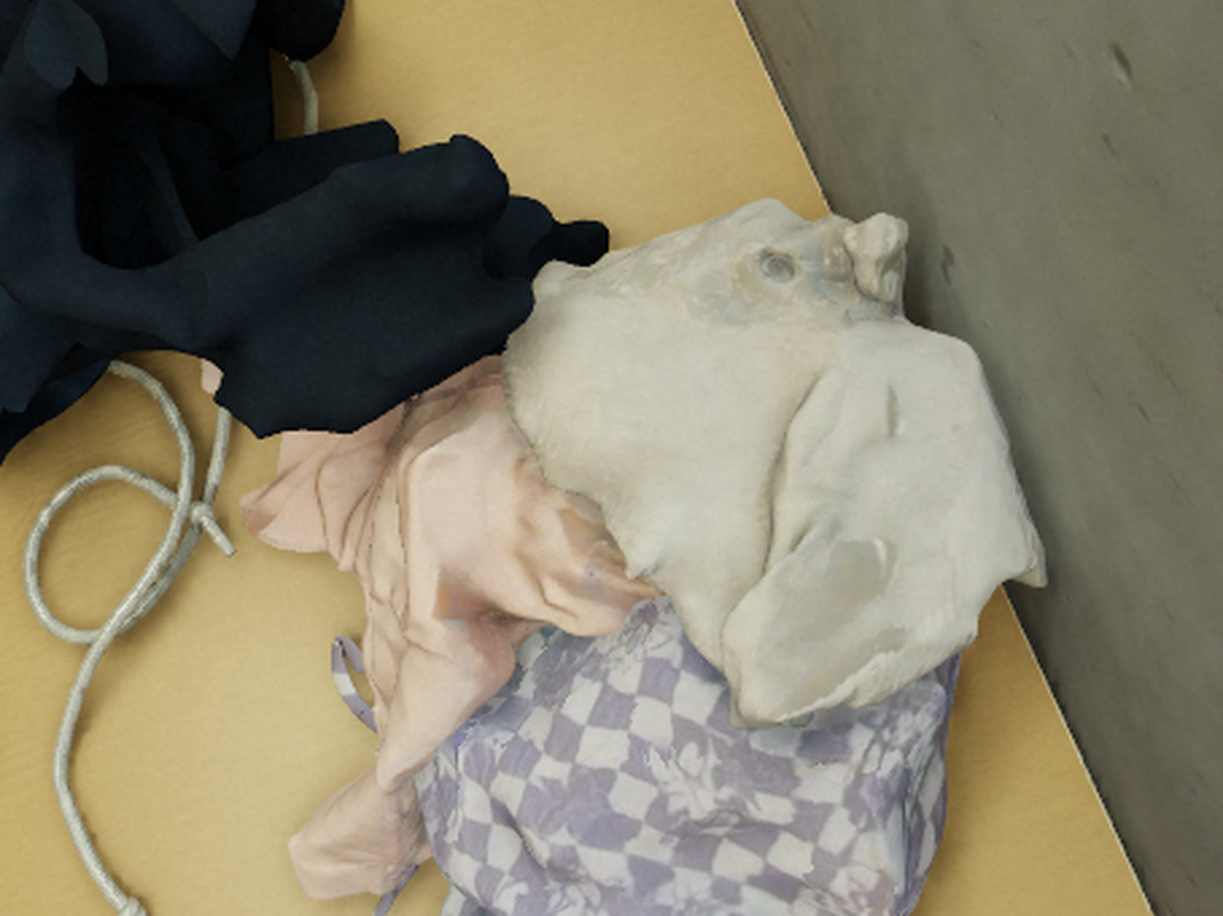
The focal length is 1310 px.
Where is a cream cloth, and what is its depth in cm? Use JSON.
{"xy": [747, 356], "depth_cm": 47.6}
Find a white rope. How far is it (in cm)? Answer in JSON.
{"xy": [125, 906], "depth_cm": 55.4}
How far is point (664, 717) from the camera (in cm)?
45.1
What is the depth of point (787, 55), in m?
0.582
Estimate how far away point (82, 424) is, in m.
0.636
